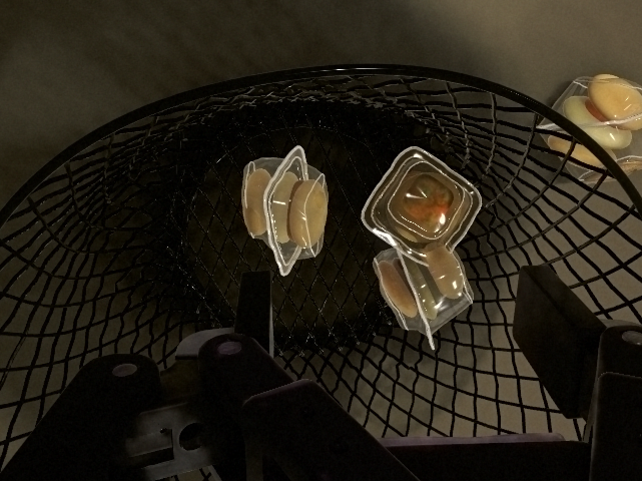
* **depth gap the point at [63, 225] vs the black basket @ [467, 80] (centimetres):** 4.6
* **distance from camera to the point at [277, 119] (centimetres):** 24.9
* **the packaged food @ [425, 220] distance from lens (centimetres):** 23.5
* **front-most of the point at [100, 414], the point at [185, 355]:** point at [100, 414]
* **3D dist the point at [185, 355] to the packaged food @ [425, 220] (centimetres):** 13.0
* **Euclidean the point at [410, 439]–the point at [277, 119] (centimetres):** 17.3
